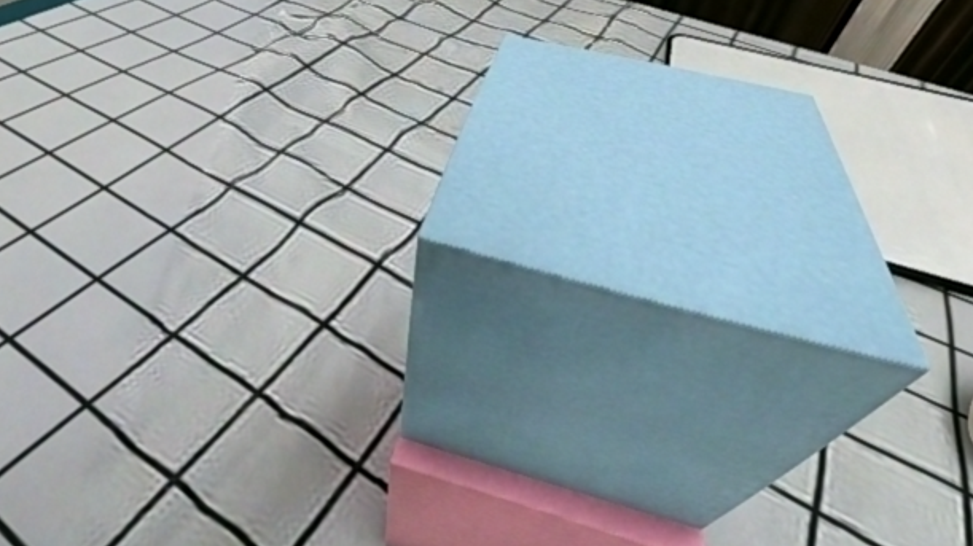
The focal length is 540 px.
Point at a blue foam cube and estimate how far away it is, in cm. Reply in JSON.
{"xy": [690, 218], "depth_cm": 8.7}
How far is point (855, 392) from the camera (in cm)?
7.6
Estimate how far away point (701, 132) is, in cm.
10.5
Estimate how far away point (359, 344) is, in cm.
22.5
